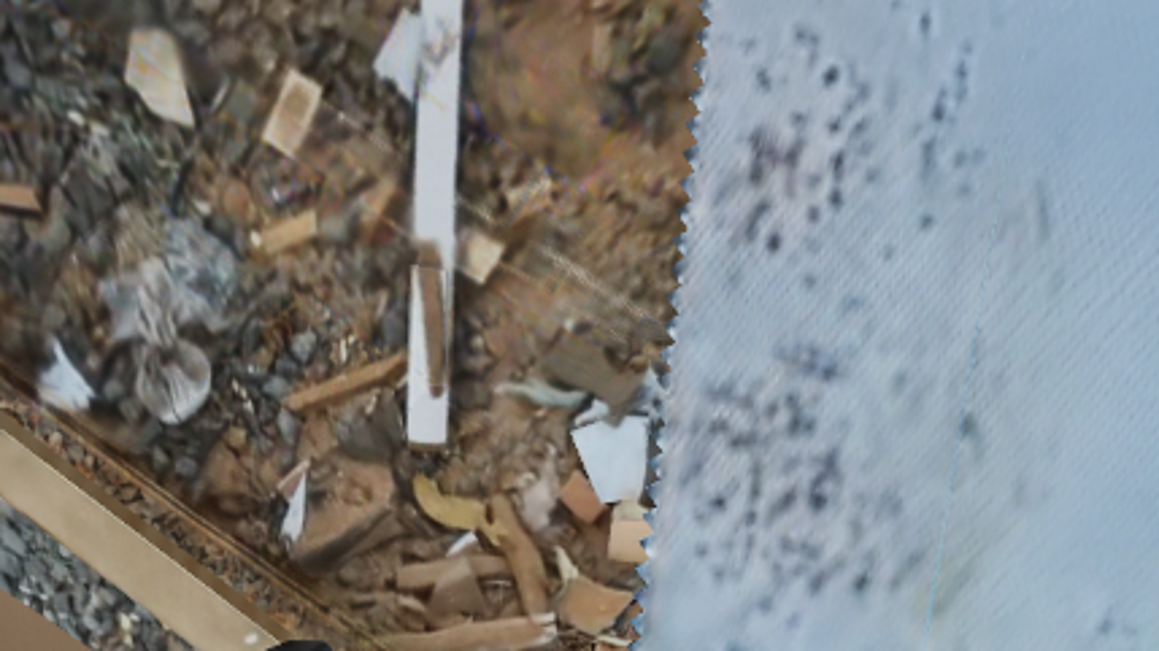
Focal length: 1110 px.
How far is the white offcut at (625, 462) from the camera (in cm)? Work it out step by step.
True size ≈ 7.2 cm
Opposite edges: (610, 419), (636, 491)
Size in the image = sqrt((636 - 610)^2 + (491 - 419)^2) = 77 px
Distance from the camera = focal length * true size / size in the image = 1110 * 7.2 / 77 = 103.8 cm
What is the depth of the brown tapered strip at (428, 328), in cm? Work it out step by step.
True size ≈ 11.8 cm
Opposite edges: (426, 391), (430, 267)
Size in the image = sqrt((430 - 426)^2 + (391 - 267)^2) = 124 px
Distance from the camera = focal length * true size / size in the image = 1110 * 11.8 / 124 = 105.6 cm
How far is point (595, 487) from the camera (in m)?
1.05
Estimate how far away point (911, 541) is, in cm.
15.0
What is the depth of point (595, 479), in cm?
105.3
